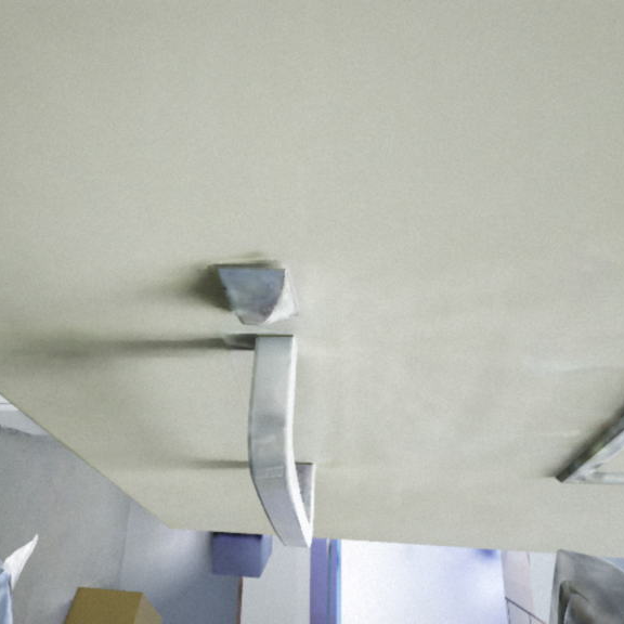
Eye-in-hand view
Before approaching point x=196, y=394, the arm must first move 2.4 centimetres left and 2.4 centimetres up.
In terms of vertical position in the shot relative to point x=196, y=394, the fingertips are further down.
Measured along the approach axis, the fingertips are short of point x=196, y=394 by 4.9 centimetres.
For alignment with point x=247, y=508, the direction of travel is left.
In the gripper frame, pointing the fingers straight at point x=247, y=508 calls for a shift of 1.5 centimetres left and 5.4 centimetres down.
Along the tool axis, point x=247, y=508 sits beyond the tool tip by 14.9 centimetres.
